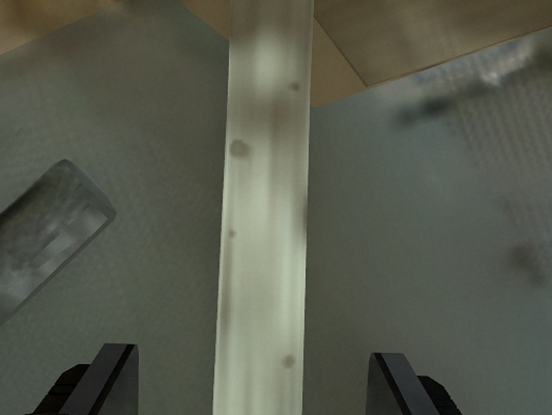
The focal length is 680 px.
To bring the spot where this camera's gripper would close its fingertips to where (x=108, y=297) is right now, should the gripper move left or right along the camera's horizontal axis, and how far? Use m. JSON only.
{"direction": "left", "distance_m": 0.039}

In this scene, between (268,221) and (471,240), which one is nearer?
(268,221)

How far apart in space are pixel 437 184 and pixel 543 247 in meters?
0.03

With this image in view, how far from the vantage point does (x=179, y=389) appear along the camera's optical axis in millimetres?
181

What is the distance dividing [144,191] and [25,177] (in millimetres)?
31

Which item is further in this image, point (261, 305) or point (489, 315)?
point (489, 315)

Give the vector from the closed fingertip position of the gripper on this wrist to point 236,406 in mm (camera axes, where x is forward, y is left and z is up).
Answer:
(12, 4, -6)

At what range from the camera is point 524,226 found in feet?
0.60

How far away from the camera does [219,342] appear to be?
165mm

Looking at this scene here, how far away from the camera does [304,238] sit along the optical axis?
166 millimetres

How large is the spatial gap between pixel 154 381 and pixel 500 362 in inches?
3.62

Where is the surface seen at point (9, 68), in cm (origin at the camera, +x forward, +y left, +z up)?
(17.7, 6.9, 3.6)

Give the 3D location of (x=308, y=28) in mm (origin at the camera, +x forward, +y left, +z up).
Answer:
(163, -8, 43)

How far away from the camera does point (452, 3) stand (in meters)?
0.18

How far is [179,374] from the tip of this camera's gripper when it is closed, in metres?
0.04

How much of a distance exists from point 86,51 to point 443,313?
0.12 m

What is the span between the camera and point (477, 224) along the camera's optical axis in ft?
0.60

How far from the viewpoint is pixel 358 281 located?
181 millimetres

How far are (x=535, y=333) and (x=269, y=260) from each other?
0.253 ft

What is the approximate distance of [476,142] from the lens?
18.1 cm

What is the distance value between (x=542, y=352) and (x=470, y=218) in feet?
0.13

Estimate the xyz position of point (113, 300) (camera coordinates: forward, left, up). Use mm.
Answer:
(179, 43, -24)

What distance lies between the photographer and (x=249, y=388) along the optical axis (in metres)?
0.16

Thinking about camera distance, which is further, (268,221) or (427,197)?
(427,197)
